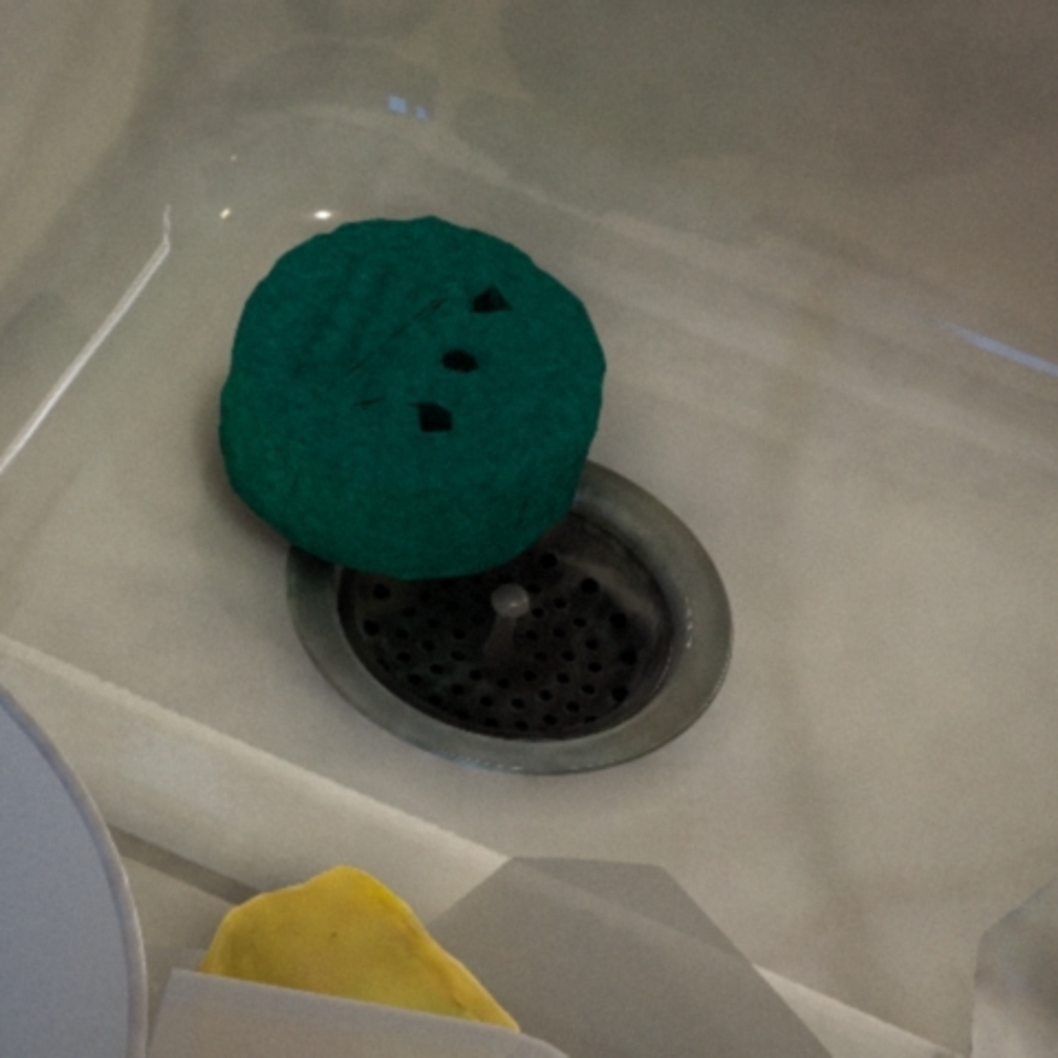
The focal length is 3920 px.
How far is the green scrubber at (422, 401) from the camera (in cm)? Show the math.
Actual span ≈ 9.4 cm
Edges: (233, 342), (588, 454)
Span in pixels = √((588 − 233)² + (454 − 342)²) = 372 px
Distance = focal length × actual span ÷ span in pixels = 3920 × 9.4 ÷ 372 = 99.1 cm
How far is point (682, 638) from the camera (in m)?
1.011
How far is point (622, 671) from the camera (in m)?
1.021
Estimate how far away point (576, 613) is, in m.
1.034
